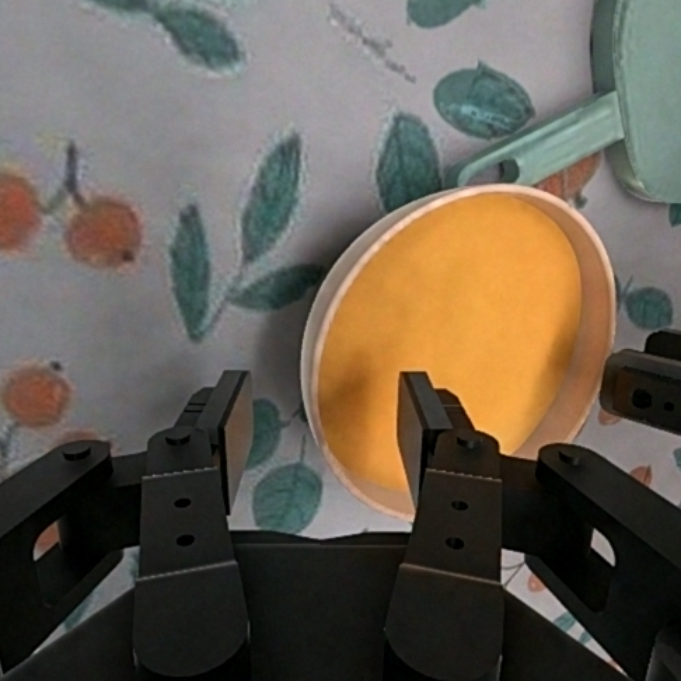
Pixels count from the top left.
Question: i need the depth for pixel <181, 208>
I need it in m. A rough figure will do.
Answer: 0.19 m or so.

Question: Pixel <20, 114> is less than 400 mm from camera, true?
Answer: Yep.

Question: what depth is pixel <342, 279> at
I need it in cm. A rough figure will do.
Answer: Roughly 17 cm from the viewpoint.

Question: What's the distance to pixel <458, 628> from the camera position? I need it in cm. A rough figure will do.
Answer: Looks like 6 cm.

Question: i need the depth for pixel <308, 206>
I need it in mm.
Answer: It's 212 mm away.

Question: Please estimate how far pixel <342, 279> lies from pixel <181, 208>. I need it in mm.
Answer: About 67 mm apart.

